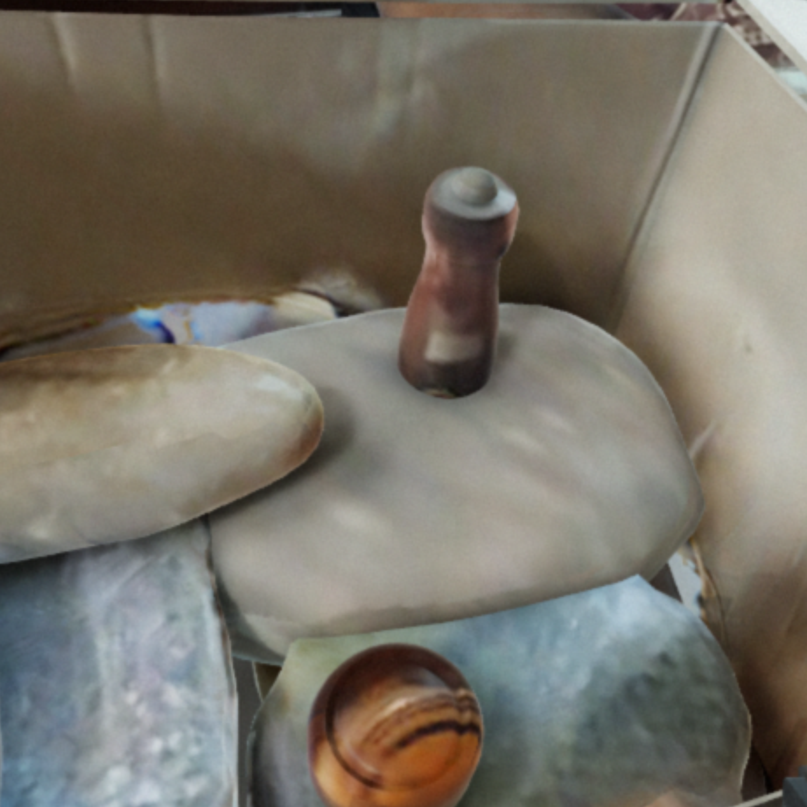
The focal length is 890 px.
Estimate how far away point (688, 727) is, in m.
0.388
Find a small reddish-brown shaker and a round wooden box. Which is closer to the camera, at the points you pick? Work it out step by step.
Small reddish-brown shaker: pixel (436, 349), depth ≈ 41.8 cm
Round wooden box: pixel (408, 732), depth ≈ 32.9 cm
Compare the depths: 32.9 < 41.8
Closer to the camera: round wooden box
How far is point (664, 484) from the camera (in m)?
0.454
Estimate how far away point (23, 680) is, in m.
0.331
